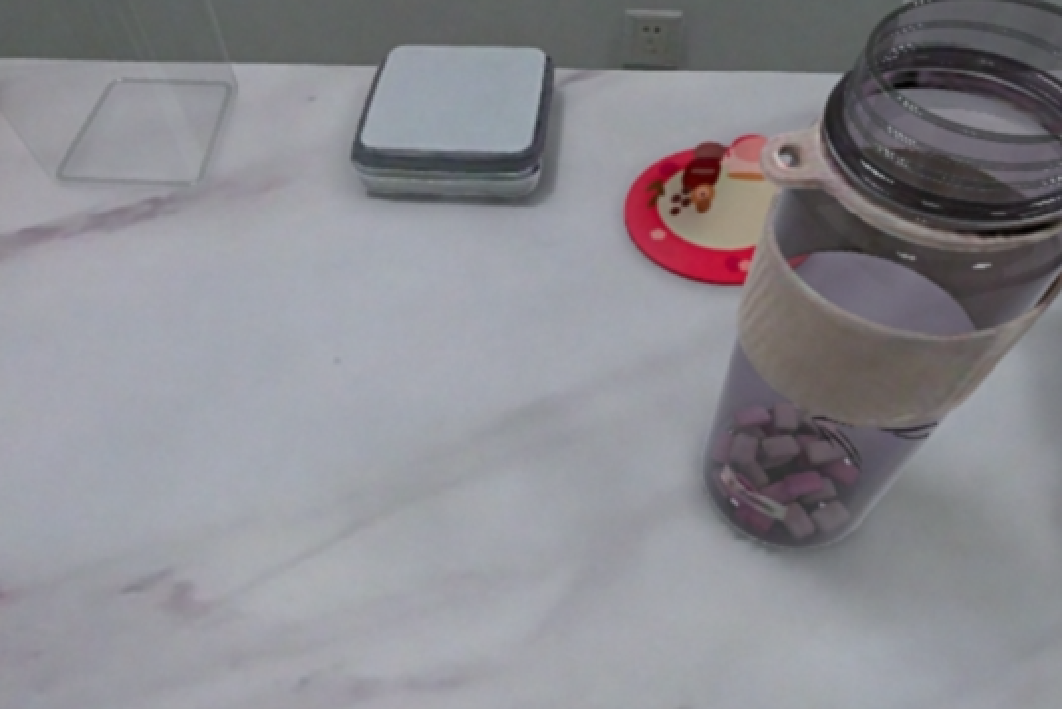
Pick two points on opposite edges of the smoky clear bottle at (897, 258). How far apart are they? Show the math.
Real size ~ 8.9 cm
Edge pixels: (765, 143), (1006, 353)
Apparent size = sqrt((1006 - 765)**2 + (353 - 143)**2) = 320 px
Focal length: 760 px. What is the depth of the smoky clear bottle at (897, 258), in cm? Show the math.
Depth = focal length * real size / apparent size = 760 * 8.9 / 320 = 21.1 cm
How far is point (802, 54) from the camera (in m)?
1.201
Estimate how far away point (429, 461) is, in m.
0.366
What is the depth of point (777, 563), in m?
0.333
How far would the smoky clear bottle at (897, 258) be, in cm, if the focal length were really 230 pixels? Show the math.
Depth = focal length * real size / apparent size = 230 * 8.9 / 320 = 6.4 cm
